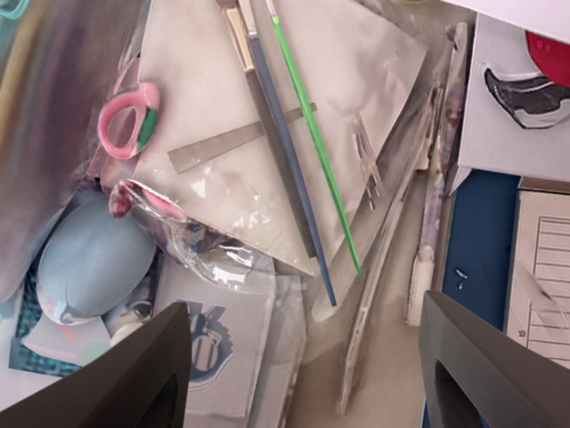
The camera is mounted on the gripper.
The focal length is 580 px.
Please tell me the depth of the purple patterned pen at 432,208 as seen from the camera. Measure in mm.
299 millimetres
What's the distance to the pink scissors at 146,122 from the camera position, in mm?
249 millimetres
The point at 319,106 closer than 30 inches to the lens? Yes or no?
yes
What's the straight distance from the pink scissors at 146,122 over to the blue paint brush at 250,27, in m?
0.065 metres
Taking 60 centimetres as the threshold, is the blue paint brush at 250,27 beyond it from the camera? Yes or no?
no
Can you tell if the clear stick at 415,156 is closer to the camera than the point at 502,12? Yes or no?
no
